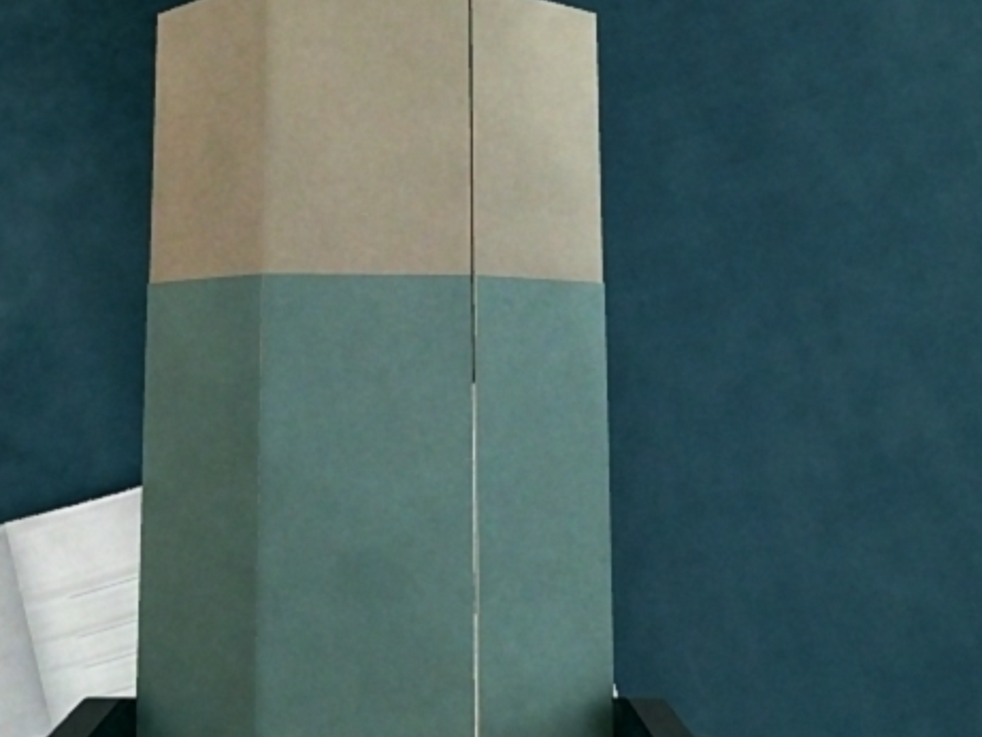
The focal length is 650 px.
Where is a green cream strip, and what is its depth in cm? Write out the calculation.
Location: (295, 109)
Opposite edges: (144, 400), (607, 400)
Size in pixels = 607 − 144 = 463 px
Physical size ≈ 6.5 cm
Distance from the camera = focal length × physical size ÷ size in pixels = 650 × 6.5 ÷ 463 = 9.1 cm
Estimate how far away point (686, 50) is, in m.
0.197
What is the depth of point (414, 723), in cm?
8.2
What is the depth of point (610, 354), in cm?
18.9
